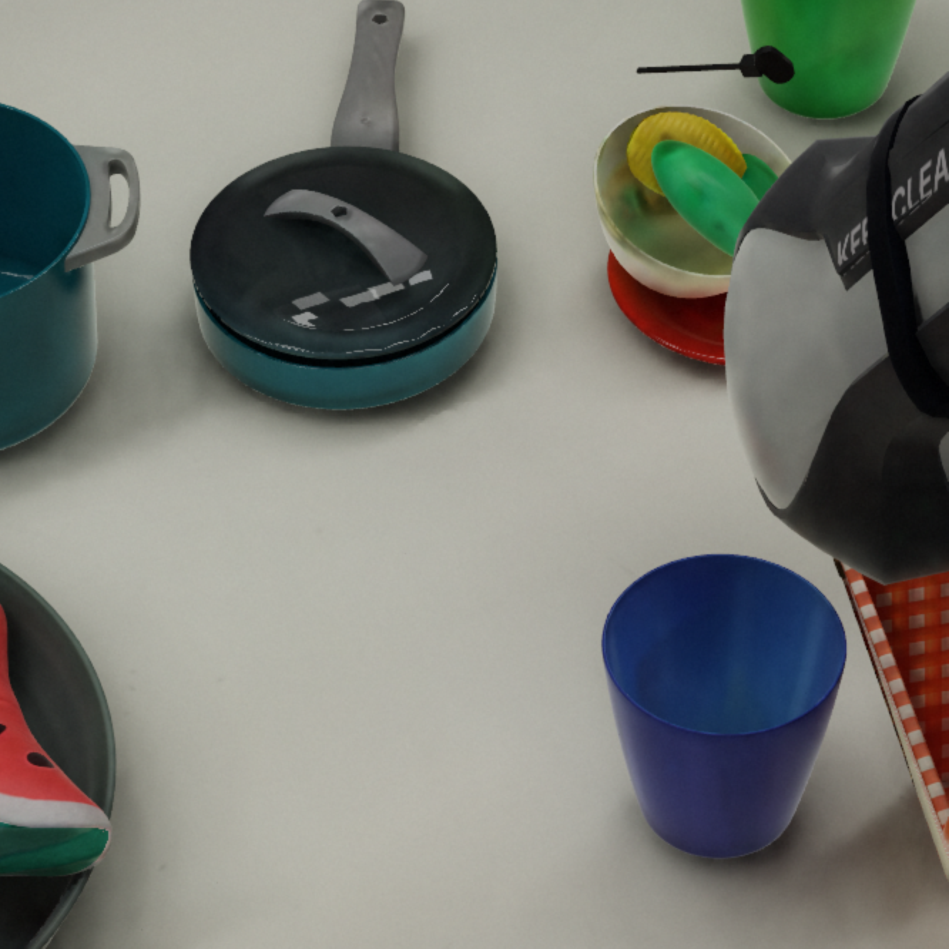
Looking at the blue cup at pixel (676, 643), how wide is it?

0.07 metres

